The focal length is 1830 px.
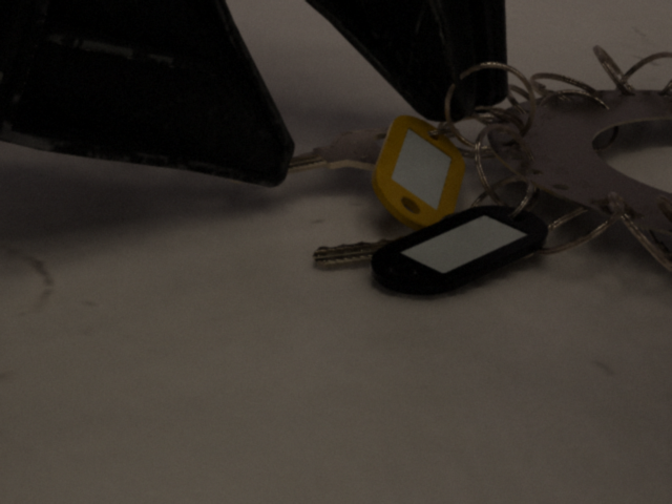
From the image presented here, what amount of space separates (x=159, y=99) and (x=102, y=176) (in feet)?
0.178

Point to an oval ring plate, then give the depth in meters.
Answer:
(575, 158), 0.456 meters

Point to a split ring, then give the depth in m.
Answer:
[515,120], 0.466 m

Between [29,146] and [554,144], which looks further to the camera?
[554,144]

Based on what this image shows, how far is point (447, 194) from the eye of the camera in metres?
0.442

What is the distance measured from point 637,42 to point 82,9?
0.900 feet

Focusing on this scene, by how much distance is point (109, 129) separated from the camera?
1.371ft

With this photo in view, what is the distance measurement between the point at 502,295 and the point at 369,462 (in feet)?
0.288

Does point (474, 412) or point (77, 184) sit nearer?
point (474, 412)

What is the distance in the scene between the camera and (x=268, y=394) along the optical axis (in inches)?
13.57

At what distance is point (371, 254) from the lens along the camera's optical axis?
16.18 inches

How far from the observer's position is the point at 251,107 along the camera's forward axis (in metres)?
0.433

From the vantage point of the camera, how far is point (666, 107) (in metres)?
0.512

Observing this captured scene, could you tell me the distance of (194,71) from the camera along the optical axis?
1.388 ft

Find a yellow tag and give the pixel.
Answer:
[431,192]

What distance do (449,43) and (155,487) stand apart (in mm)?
181

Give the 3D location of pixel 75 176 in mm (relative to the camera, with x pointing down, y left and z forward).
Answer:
(-19, 67, 469)

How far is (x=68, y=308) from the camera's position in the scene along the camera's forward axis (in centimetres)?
38.3

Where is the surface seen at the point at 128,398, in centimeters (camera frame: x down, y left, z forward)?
(2.7, 3.9, 34.1)

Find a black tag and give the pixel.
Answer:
(488, 230)

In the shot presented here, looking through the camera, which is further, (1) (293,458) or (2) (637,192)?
(2) (637,192)
